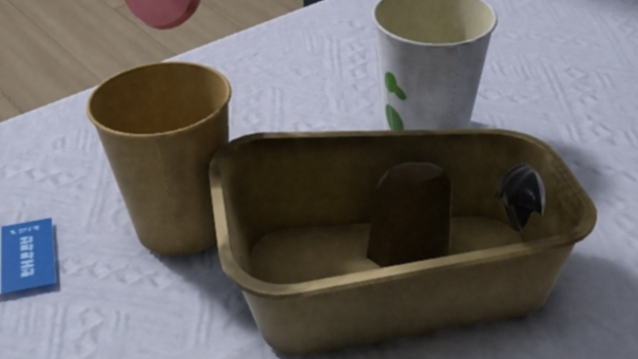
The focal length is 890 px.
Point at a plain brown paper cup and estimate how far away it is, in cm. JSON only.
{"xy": [160, 151], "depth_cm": 42.2}
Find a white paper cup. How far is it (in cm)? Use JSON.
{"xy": [439, 25], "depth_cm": 54.7}
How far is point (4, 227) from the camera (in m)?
0.487
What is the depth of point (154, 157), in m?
0.424
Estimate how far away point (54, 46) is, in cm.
212.1
